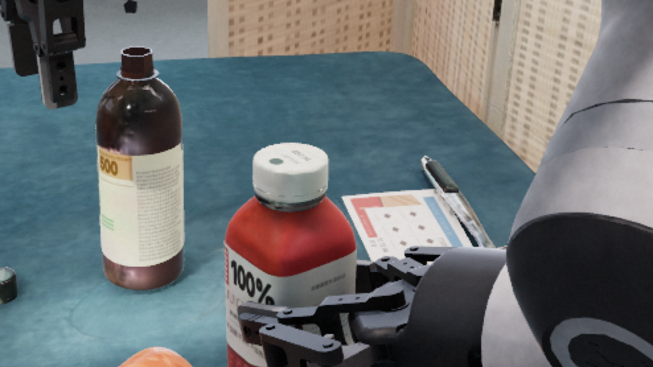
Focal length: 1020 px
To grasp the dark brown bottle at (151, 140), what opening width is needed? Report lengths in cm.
6.5

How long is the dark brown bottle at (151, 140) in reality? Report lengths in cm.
19.2

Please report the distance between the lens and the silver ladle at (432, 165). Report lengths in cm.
100.8

